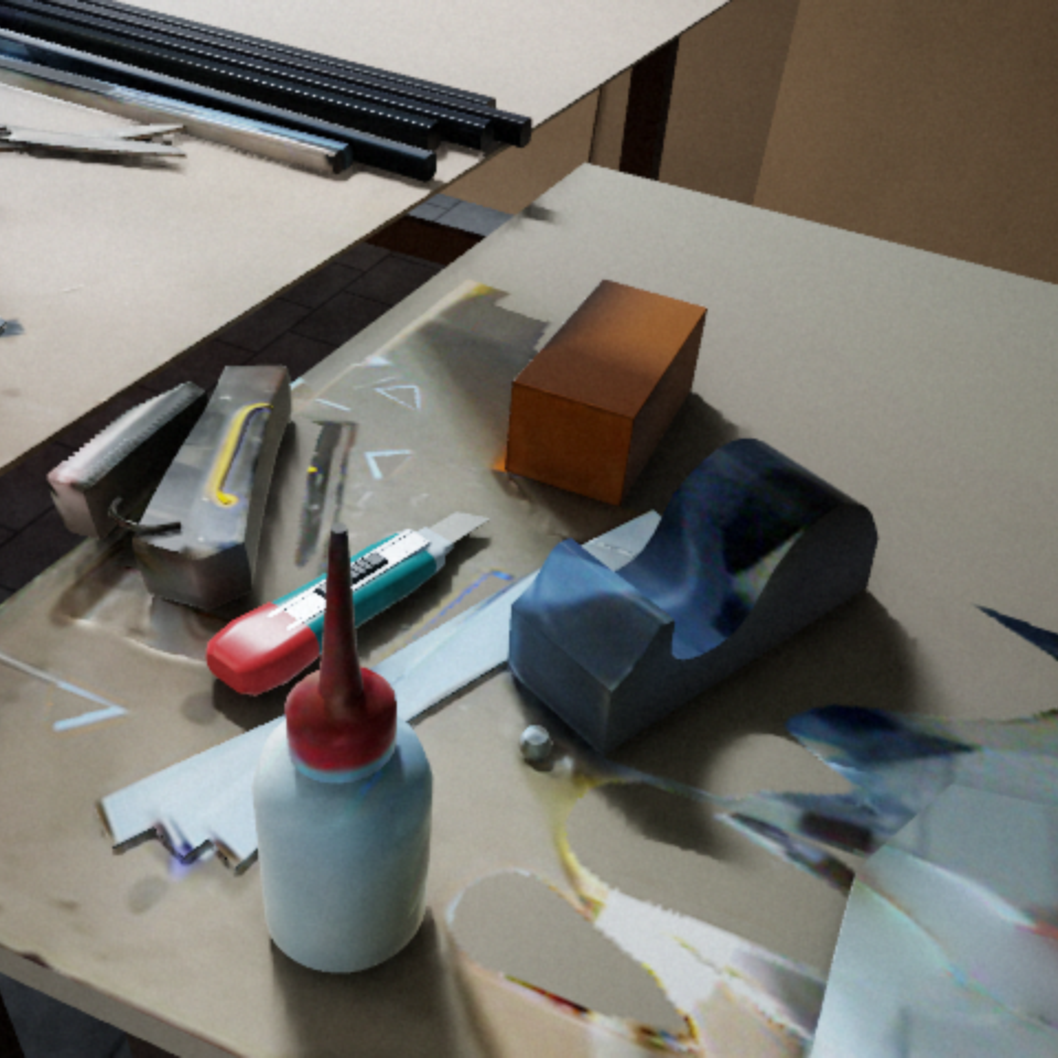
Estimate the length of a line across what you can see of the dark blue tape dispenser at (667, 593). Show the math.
Actual size ~ 15.8 cm
Opposite edges: (524, 685), (834, 487)
Apparent size = sqrt((834 - 524)**2 + (685 - 487)**2) = 368 px
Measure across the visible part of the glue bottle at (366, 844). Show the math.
Actual size ~ 5.0 cm
Opposite edges: (258, 846), (429, 843)
Apparent size = sqrt((429 - 258)**2 + (846 - 843)**2) = 171 px
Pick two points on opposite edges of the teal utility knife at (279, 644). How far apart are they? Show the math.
Actual size ~ 3.3 cm
Opposite edges: (260, 607), (295, 676)
Apparent size = sqrt((295 - 260)**2 + (676 - 607)**2) = 77 px
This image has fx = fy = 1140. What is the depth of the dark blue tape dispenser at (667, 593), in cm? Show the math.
Depth = focal length * actual size / apparent size = 1140 * 15.8 / 368 = 48.9 cm
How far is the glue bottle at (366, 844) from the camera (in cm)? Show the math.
Depth = focal length * actual size / apparent size = 1140 * 5.0 / 171 = 33.3 cm
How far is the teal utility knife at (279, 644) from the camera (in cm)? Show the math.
Depth = focal length * actual size / apparent size = 1140 * 3.3 / 77 = 48.9 cm
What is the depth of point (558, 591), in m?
0.457
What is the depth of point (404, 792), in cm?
33.0
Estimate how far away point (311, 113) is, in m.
0.833
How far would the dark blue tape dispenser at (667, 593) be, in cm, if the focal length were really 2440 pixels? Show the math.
Depth = focal length * actual size / apparent size = 2440 * 15.8 / 368 = 104.8 cm
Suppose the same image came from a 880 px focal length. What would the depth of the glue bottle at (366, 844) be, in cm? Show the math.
Depth = focal length * actual size / apparent size = 880 * 5.0 / 171 = 25.7 cm
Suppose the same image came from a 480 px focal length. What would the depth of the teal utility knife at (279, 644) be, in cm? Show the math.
Depth = focal length * actual size / apparent size = 480 * 3.3 / 77 = 20.6 cm
